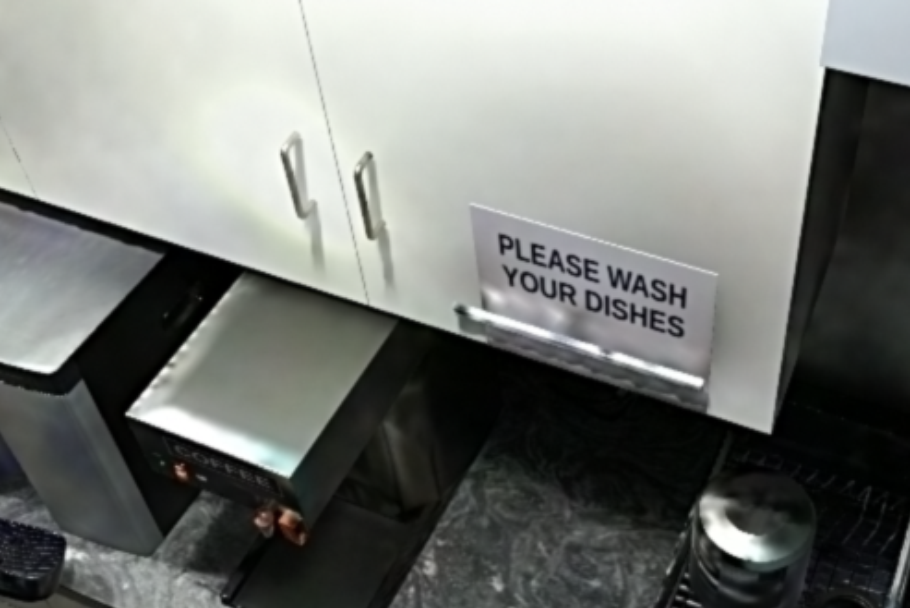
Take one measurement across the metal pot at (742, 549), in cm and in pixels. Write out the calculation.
Actual span ~ 14.3 cm
Opposite edges: (692, 539), (809, 553)
Span in pixels = sqrt((809 - 692)**2 + (553 - 539)**2) = 118 px
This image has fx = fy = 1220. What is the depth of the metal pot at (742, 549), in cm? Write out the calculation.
Depth = focal length * actual span / span in pixels = 1220 * 14.3 / 118 = 147.8 cm
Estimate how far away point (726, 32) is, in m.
0.953
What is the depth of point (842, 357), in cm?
168.2
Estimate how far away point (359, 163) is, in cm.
121.4
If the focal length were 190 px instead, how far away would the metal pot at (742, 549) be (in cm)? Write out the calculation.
Depth = focal length * actual span / span in pixels = 190 * 14.3 / 118 = 23.0 cm
